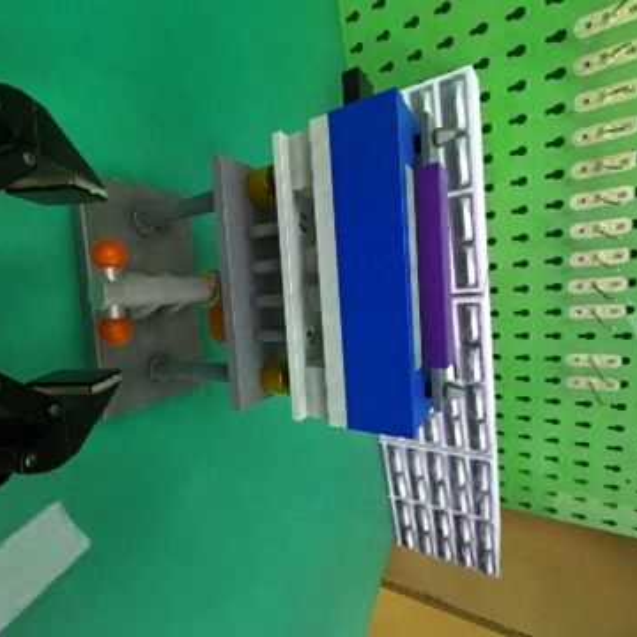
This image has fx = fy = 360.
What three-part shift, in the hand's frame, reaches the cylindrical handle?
For the jaws to reach the cylindrical handle, they need to travel 0.003 metres to the right, 0.018 metres down and 0.010 metres forward.

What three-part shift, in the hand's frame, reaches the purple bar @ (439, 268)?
For the jaws to reach the purple bar @ (439, 268), they need to travel 0.155 metres to the right, 0.009 metres up and 0.014 metres forward.

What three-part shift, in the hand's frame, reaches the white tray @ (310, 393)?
For the jaws to reach the white tray @ (310, 393), they need to travel 0.098 metres to the right, 0.056 metres down and 0.033 metres forward.

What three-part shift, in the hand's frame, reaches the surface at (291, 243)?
For the jaws to reach the surface at (291, 243), they need to travel 0.087 metres to the right, 0.023 metres up and 0.033 metres forward.

